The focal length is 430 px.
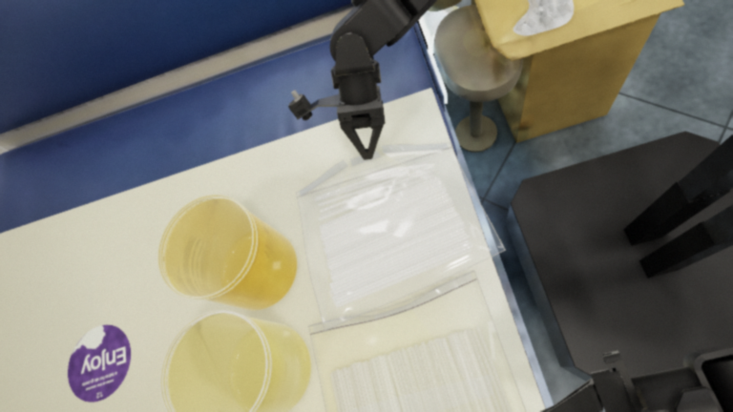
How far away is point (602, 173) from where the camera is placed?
128.5cm

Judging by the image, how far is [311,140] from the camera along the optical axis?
2.621ft

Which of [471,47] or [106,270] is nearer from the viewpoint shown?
[106,270]

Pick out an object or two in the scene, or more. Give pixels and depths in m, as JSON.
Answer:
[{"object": "orange clear container", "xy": [193, 244], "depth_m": 0.664}]

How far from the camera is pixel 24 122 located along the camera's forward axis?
4.393 ft

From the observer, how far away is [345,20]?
1.899 ft

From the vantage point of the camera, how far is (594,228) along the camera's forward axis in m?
1.238

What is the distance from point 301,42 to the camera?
1.333 metres

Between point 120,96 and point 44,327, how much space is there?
836 millimetres

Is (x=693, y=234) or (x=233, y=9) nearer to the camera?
(x=693, y=234)

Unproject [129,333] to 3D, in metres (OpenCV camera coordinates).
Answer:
(-0.413, 0.222, 0.751)

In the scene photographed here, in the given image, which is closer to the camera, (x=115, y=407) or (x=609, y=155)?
(x=115, y=407)

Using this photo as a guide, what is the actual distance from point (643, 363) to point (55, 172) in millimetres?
1760

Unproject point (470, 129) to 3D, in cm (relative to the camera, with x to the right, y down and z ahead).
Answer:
(40.6, -30.2, 169.3)

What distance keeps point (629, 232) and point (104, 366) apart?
127.2cm

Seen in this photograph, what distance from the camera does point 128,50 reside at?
1183 millimetres

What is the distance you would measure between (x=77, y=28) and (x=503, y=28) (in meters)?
1.096

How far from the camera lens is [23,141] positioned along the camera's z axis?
1455mm
